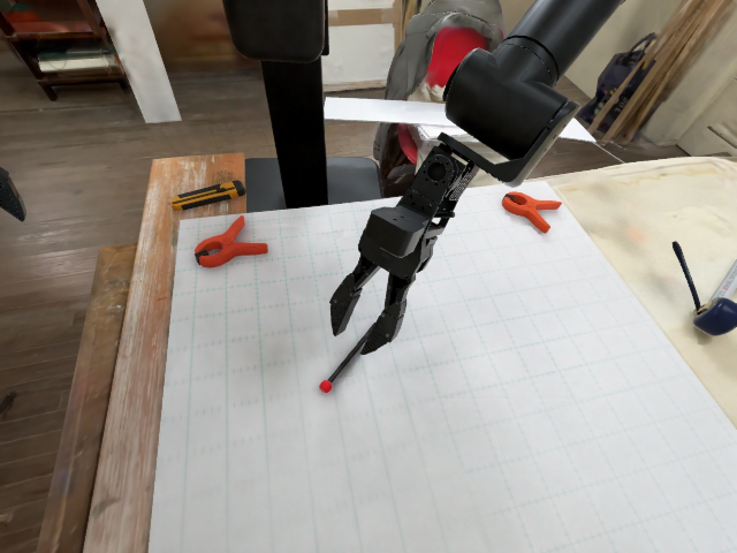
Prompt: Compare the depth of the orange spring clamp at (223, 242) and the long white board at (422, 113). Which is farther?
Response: In terms of distance to the camera, between the orange spring clamp at (223, 242) and the long white board at (422, 113) the larger belongs to the long white board.

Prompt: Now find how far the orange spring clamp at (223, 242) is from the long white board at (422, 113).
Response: Between the long white board at (422, 113) and the orange spring clamp at (223, 242), the distance is 97.0cm.

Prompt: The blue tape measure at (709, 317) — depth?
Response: The distance between the lens and the blue tape measure at (709, 317) is 57.4cm.

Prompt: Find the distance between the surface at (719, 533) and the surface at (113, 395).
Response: The straight-line distance between the surface at (719, 533) and the surface at (113, 395) is 80.7cm.

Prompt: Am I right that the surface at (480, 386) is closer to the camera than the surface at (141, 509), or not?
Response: No.

